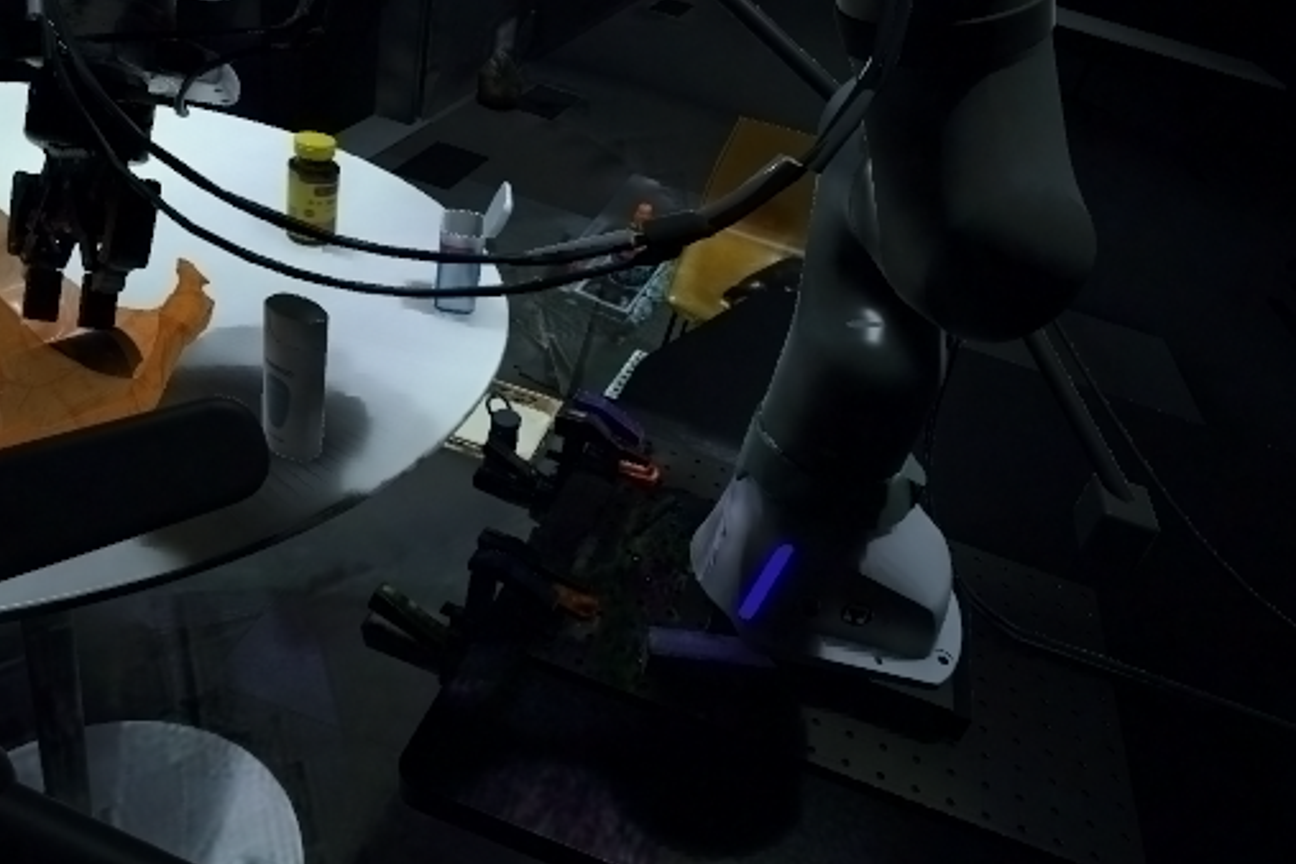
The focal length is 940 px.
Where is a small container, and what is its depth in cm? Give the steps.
Pixel: (476, 228)
Edges: (439, 241), (510, 209)
Size in pixels = √((510 - 439)² + (241 - 209)²) = 78 px
Real size ≈ 7.3 cm
Depth = focal length · real size / size in pixels = 940 · 7.3 / 78 = 88.0 cm
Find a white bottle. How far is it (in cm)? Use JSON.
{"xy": [282, 392], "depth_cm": 65.4}
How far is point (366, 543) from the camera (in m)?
2.042
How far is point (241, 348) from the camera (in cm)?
78.5
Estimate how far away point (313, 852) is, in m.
1.484
